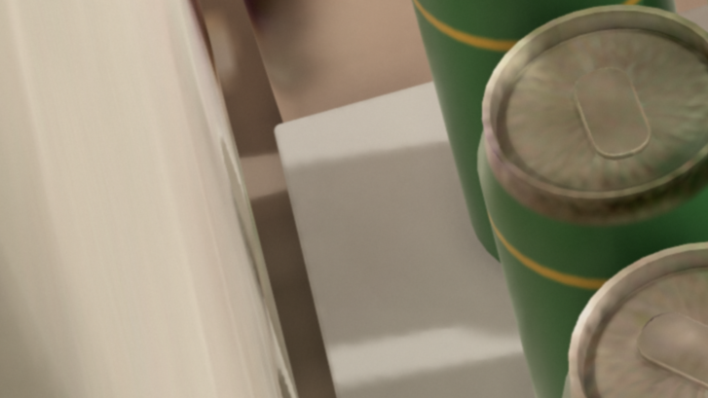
Q: How far from the surface at column 348, row 42 is the surface at column 408, row 79?
(A) 7.8 centimeters
(B) 4.3 centimeters
(C) 2.4 centimeters
A: (C) 2.4 centimeters
Q: In this picture, how far from the camera is the surface at column 697, row 126?
(A) 30.6 centimeters
(B) 58.2 centimeters
(C) 16.0 centimeters
(D) 8.4 centimeters
A: (B) 58.2 centimeters
Q: Can you see whether the surface at column 456, row 16 or the surface at column 348, row 42 is farther from the camera?
(A) the surface at column 348, row 42
(B) the surface at column 456, row 16
A: (A) the surface at column 348, row 42
Q: Distance of the surface at column 465, row 199 relative to the surface at column 456, row 16?
(A) 8.2 centimeters
(B) 3.7 centimeters
(C) 5.5 centimeters
(D) 12.1 centimeters
A: (A) 8.2 centimeters
Q: Can you tell how far the surface at column 365, row 156 is from the camera?
(A) 137.5 centimeters
(B) 74.6 centimeters
A: (B) 74.6 centimeters
Q: how far is the surface at column 365, row 156 from the surface at column 697, row 126 in real life
(A) 9.0 centimeters
(B) 34.3 centimeters
(C) 17.6 centimeters
(D) 66.7 centimeters
A: (C) 17.6 centimeters
